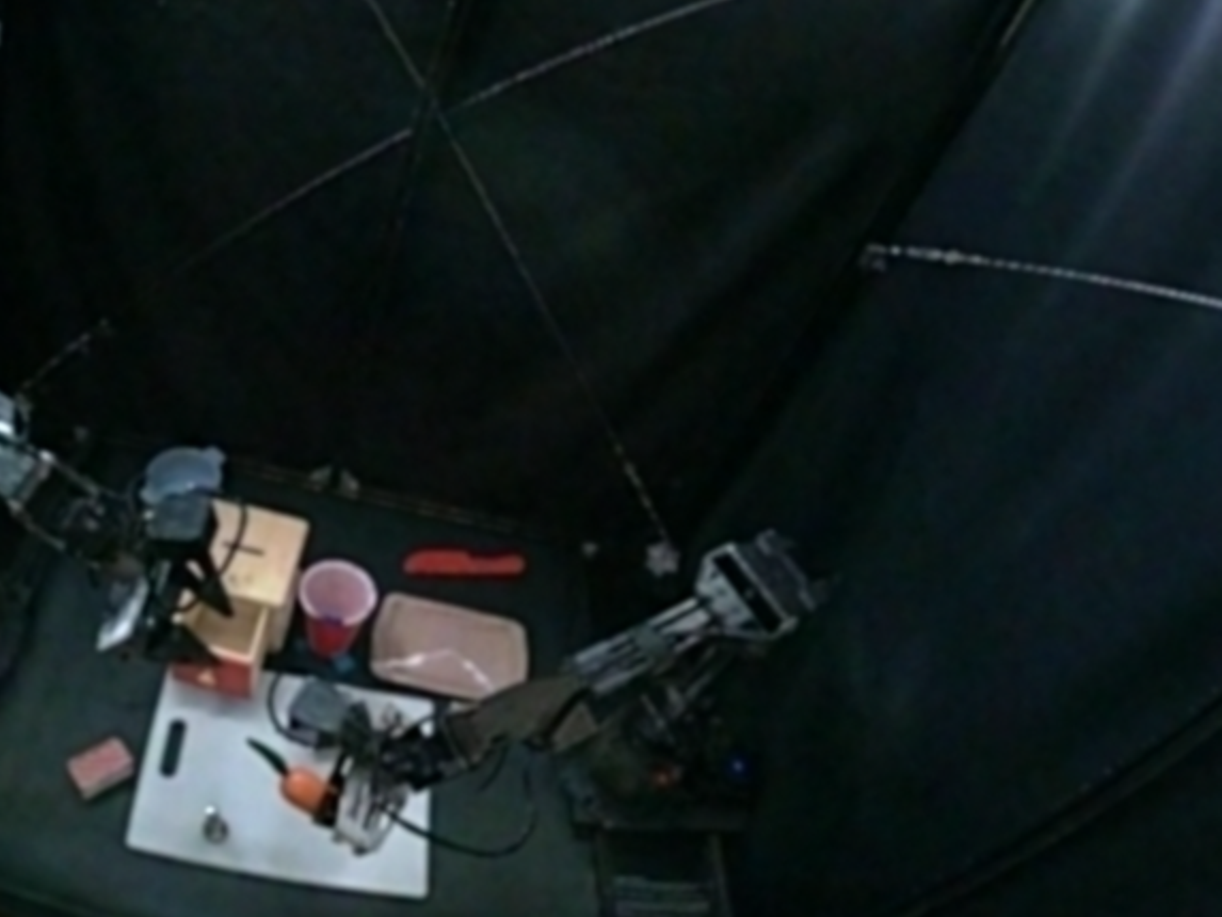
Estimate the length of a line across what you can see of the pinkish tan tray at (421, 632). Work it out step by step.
Real size ~ 22.7 cm
Edges: (373, 632), (526, 667)
Size in pixels = sqrt((526 - 373)**2 + (667 - 632)**2) = 157 px
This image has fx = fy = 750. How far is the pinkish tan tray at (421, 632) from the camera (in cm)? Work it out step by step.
Depth = focal length * real size / size in pixels = 750 * 22.7 / 157 = 108.4 cm
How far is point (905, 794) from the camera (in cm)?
67.7
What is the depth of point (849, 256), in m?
0.95
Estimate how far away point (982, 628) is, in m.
0.66
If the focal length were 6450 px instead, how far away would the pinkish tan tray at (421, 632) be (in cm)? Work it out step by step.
Depth = focal length * real size / size in pixels = 6450 * 22.7 / 157 = 932.6 cm
